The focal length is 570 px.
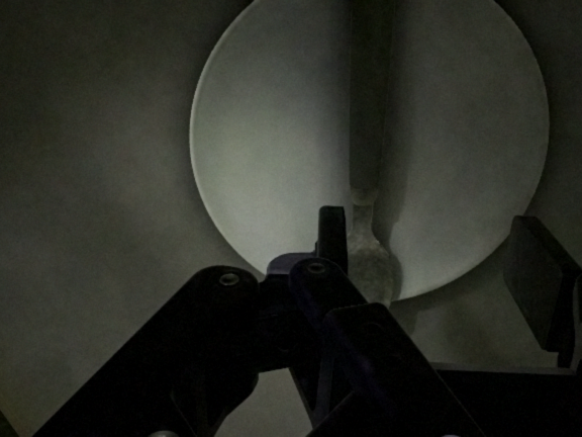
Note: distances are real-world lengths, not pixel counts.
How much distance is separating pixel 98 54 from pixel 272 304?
0.499ft

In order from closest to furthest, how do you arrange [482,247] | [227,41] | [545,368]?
[545,368] → [227,41] → [482,247]

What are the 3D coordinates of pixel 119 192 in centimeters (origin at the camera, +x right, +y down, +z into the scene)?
(-7.4, -1.1, 24.9)

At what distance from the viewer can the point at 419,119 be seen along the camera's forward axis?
224 mm

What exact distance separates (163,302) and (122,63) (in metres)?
0.111

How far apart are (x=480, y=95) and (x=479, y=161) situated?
2.7 cm

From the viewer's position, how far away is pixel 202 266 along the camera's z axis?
0.263 meters

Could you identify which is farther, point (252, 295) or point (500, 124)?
point (500, 124)

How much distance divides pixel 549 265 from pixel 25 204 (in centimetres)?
21.5

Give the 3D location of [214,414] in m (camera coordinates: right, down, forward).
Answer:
(-0.015, 0.039, 0.115)

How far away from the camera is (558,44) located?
21.5 centimetres

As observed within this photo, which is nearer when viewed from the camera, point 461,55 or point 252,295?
point 252,295

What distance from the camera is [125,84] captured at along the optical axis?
0.230 meters

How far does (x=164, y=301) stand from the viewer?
0.271 m

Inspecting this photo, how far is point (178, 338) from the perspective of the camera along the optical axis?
0.100 m

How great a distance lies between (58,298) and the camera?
0.273 m

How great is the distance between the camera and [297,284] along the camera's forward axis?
11.8 centimetres
